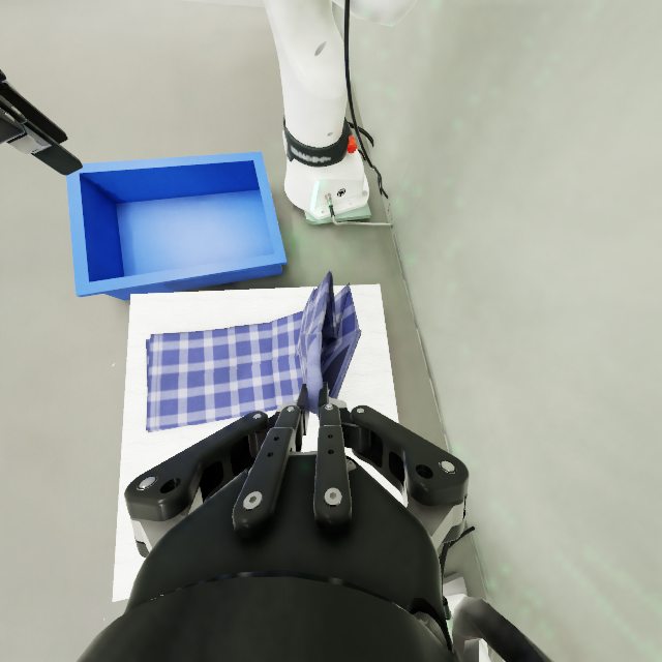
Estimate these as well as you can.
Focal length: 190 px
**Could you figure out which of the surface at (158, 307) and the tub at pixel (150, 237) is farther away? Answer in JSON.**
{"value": "tub at pixel (150, 237)"}

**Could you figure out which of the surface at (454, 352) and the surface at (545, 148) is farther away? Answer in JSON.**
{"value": "surface at (454, 352)"}

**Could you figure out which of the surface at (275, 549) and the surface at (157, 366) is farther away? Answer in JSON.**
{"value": "surface at (157, 366)"}

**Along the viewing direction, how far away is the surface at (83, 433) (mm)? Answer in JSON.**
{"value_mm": 378}

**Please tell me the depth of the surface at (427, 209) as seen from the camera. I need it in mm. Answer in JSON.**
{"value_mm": 399}

